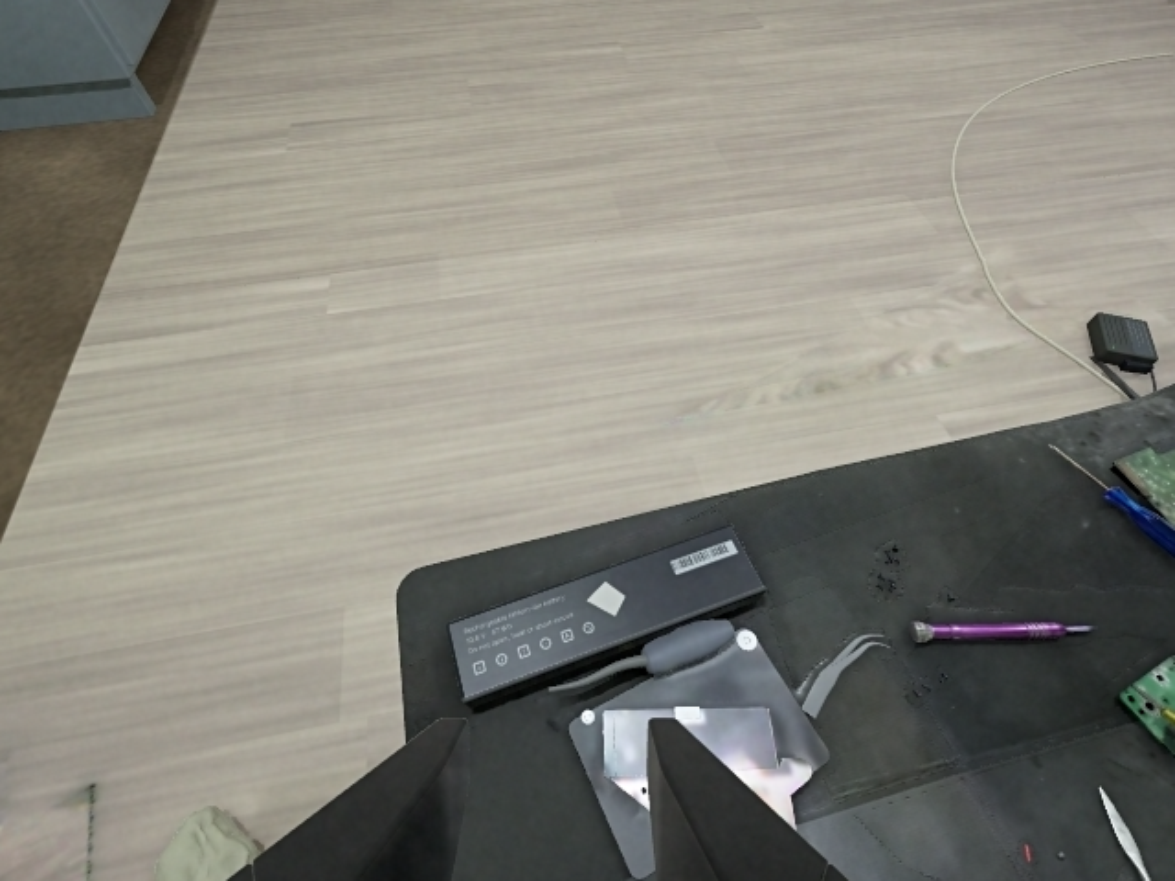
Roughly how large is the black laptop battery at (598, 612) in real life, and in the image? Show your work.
Physical size: about 20.4 cm
Endpoints: (455, 666), (750, 556)
Size in pixels = sqrt((750 - 455)^2 + (666 - 556)^2) = 315 px
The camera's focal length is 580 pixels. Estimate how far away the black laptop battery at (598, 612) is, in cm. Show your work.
Depth = focal length * physical size / size in pixels = 580 * 20.4 / 315 = 37.6 cm
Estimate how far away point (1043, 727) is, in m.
0.349
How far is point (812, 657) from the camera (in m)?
0.375
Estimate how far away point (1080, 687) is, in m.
0.361
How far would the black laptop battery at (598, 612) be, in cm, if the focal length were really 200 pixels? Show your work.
Depth = focal length * physical size / size in pixels = 200 * 20.4 / 315 = 13.0 cm
